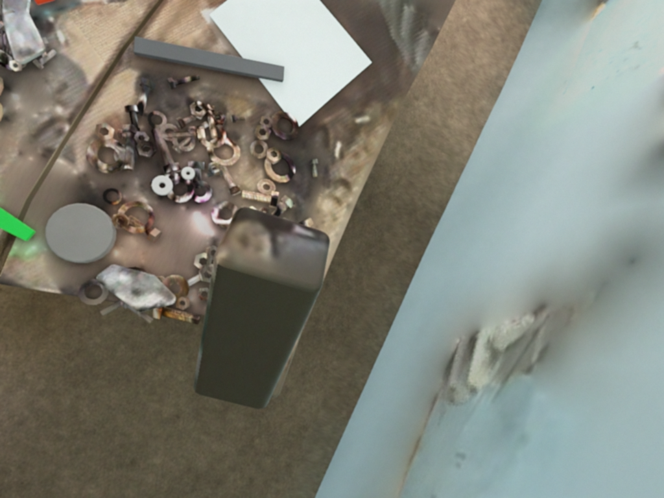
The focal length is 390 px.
So how far away from us is the upright rectangular block at pixel (237, 365) in this picture?

15.2 inches.

Which has more distance from the camera: the silvery white strip at pixel (30, 44) or the grey flat bar at pixel (161, 48)?

The grey flat bar.

Report the point-to-point distance between the grey flat bar at pixel (161, 48) and the surface at (22, 39).

5.4 inches.

